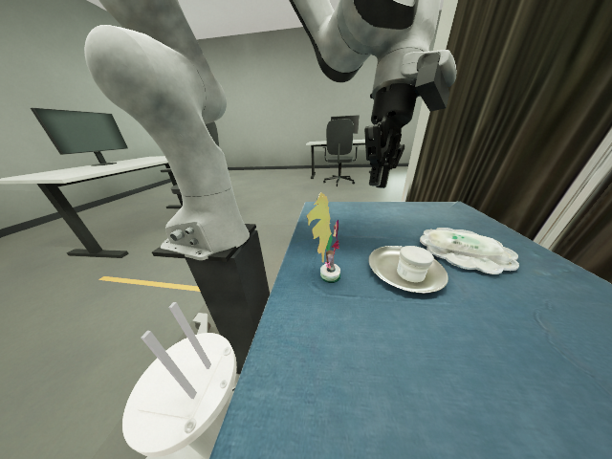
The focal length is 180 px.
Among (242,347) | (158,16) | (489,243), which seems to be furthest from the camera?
(242,347)

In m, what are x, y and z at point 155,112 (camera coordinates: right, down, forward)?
(-0.228, -0.177, 0.271)

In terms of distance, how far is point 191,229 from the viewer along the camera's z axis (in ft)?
1.348

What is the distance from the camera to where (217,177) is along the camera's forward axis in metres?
0.388

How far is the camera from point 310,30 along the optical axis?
1.179ft

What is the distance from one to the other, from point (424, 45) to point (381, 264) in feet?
1.282

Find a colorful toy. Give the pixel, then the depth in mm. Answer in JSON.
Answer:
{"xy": [329, 276], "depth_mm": 335}

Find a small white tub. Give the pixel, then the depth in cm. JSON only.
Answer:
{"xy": [417, 274], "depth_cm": 32.2}

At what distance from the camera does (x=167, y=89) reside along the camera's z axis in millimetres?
263

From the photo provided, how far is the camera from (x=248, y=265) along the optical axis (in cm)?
50.1

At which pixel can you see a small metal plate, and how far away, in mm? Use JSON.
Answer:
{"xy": [380, 258], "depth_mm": 398}

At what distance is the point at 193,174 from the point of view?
361mm

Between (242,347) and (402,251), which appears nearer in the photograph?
(402,251)

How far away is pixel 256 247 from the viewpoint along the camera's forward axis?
0.551 meters

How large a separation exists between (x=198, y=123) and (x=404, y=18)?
0.373 m

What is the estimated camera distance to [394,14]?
26.8 centimetres

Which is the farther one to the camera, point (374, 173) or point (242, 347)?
point (242, 347)

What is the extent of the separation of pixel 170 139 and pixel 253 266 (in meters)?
0.358

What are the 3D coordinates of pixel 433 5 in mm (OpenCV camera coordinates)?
(205, -360, 288)

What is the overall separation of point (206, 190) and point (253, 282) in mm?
296
